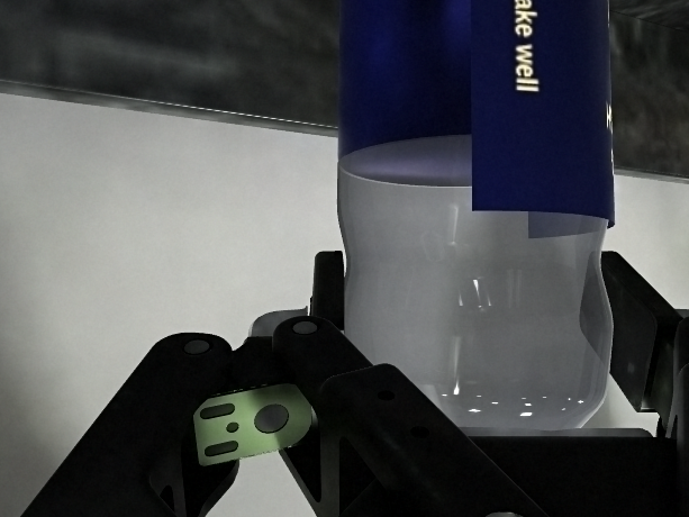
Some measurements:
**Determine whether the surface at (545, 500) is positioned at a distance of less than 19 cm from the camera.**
yes

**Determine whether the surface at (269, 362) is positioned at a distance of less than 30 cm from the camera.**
yes

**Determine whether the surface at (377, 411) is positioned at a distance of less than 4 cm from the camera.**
no

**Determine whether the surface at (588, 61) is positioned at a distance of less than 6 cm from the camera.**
no

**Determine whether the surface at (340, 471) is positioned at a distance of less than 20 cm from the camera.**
yes

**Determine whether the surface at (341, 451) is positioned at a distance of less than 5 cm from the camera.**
no

